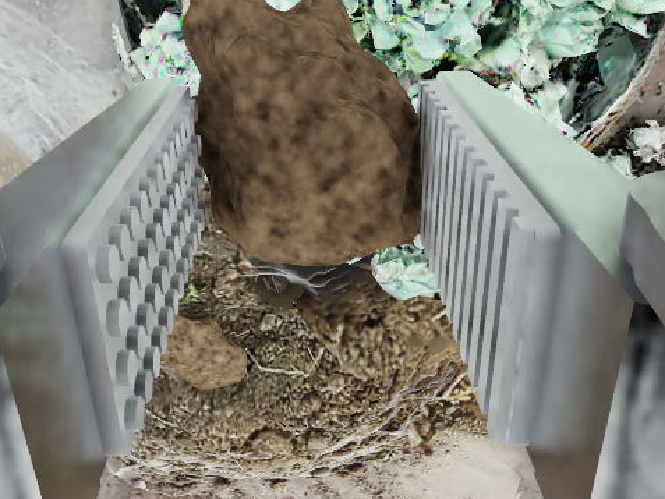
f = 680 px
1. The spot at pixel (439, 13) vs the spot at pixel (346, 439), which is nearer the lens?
The spot at pixel (439, 13).
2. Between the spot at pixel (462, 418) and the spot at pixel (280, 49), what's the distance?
31.0 cm.
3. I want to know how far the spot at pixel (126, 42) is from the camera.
27.8 cm.
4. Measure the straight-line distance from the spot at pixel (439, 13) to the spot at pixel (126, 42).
17.3 cm.
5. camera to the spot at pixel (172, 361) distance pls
29.9 cm.
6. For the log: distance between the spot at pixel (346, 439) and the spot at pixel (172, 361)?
9.4 cm.
